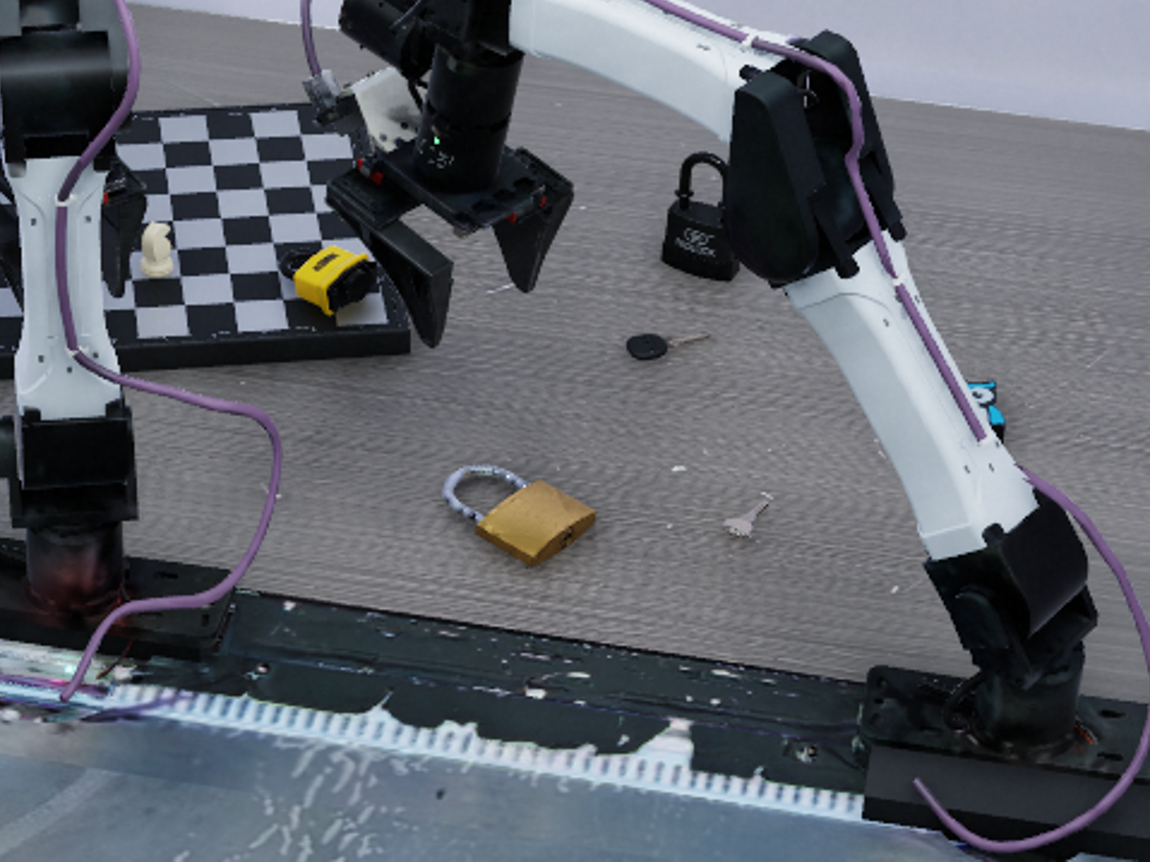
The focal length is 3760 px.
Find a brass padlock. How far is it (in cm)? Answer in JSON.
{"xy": [534, 527], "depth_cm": 250.6}
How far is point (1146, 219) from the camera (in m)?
2.844
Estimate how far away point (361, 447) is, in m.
2.601
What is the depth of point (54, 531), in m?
2.384
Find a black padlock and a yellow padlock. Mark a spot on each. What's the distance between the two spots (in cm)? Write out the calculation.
Black padlock: at (695, 241), depth ≈ 275.7 cm
Yellow padlock: at (320, 274), depth ≈ 268.7 cm
Difference in the image plane ≈ 27.4 cm
Depth difference = 275.7 - 268.7 = 7.0 cm
Straight-line distance = √(difference in the image plane² + depth difference²) = √(27.4² + 7.0²) = 28.3 cm
